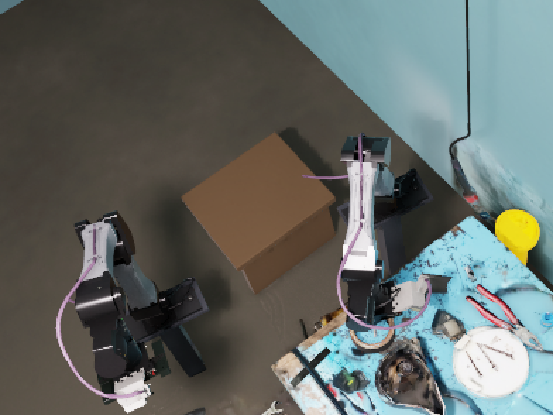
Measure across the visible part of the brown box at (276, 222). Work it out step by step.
Actual size ≈ 35.0 cm
Endpoints: (231, 161), (303, 259)
Size in pixels = √((303 − 231)² + (259 − 161)²) = 122 px
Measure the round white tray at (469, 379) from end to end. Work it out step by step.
Actual size ≈ 16.6 cm
Endpoints: (452, 362), (528, 362)
Size in pixels = 528 − 452 = 76 px
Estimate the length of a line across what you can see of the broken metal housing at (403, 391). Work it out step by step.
Actual size ≈ 12.3 cm
Endpoints: (382, 401), (434, 379)
Size in pixels = √((434 − 382)² + (401 − 379)²) = 56 px
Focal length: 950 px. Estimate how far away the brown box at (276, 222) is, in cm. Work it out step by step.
Depth = focal length × actual size / size in pixels = 950 × 35.0 / 122 = 272.5 cm
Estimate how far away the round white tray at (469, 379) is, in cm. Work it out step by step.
Depth = focal length × actual size / size in pixels = 950 × 16.6 / 76 = 207.5 cm
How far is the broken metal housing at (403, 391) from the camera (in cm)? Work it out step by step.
Depth = focal length × actual size / size in pixels = 950 × 12.3 / 56 = 208.7 cm
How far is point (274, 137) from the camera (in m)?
2.718
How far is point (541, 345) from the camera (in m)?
2.115
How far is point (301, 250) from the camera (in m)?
2.695
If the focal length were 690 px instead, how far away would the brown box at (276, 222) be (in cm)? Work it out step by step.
Depth = focal length × actual size / size in pixels = 690 × 35.0 / 122 = 198.0 cm
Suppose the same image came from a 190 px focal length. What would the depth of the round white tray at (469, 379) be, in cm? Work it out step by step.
Depth = focal length × actual size / size in pixels = 190 × 16.6 / 76 = 41.5 cm
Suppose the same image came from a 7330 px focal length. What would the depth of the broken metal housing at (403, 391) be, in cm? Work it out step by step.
Depth = focal length × actual size / size in pixels = 7330 × 12.3 / 56 = 1610.0 cm
